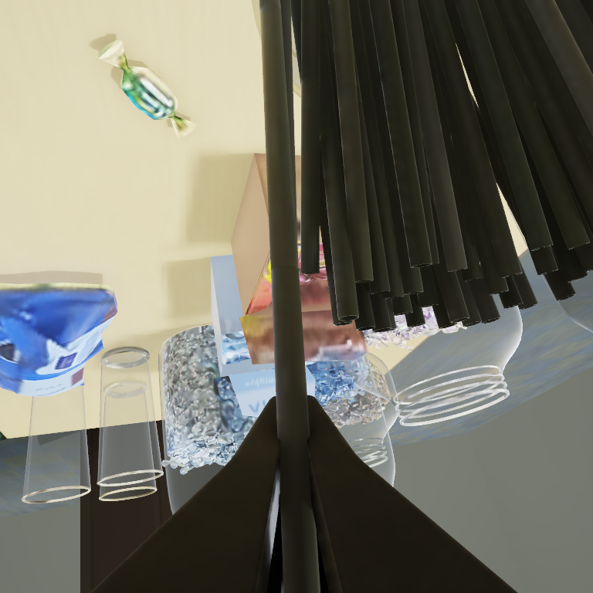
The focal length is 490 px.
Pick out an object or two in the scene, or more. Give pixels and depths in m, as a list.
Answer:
- drinking glass (123, 438): 0.525 m
- black straw (357, 215): 0.141 m
- green wrapped candy (140, 86): 0.268 m

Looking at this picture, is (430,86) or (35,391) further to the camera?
(35,391)

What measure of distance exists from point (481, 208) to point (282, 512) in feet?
0.378

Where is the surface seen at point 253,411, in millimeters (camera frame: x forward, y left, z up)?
(482, 42, -114)

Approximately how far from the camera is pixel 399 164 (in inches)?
5.36

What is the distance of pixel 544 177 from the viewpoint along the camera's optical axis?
0.473ft

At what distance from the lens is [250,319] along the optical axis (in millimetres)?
393

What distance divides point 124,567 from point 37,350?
1.363ft

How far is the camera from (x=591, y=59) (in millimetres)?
143

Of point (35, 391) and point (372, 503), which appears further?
point (35, 391)

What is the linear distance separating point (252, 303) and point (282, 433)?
29.2 cm

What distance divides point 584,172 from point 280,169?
9.2 centimetres

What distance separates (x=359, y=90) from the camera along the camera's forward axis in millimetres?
152

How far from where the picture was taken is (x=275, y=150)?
0.110 meters

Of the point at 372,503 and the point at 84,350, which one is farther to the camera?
the point at 84,350

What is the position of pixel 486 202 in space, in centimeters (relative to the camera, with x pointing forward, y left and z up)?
(15.1, -5.9, 2.9)

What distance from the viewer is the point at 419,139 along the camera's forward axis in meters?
0.149

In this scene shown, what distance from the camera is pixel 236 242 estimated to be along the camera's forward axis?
410 millimetres
